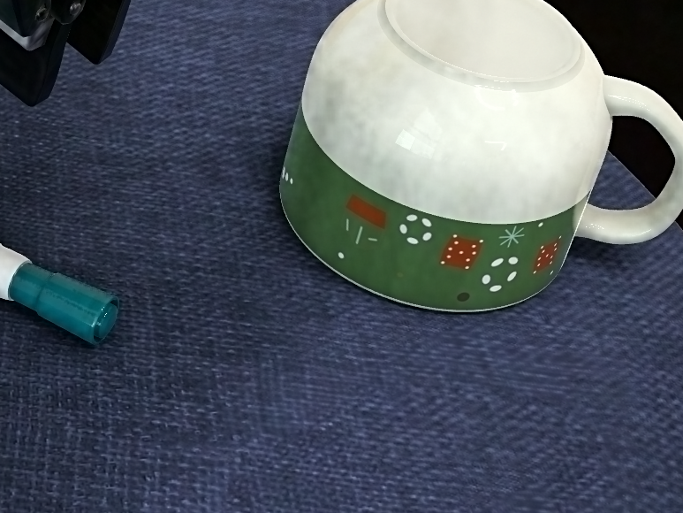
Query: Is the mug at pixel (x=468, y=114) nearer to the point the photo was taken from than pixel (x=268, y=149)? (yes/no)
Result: yes
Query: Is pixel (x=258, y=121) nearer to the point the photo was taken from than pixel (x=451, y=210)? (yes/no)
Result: no
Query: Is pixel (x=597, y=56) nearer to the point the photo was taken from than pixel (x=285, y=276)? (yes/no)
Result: no
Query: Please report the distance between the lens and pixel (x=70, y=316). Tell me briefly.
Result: It's 16.0in away.
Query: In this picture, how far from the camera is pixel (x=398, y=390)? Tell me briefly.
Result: About 17.0in.
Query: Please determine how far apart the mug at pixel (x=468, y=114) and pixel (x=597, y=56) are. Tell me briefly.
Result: roughly 43.0in
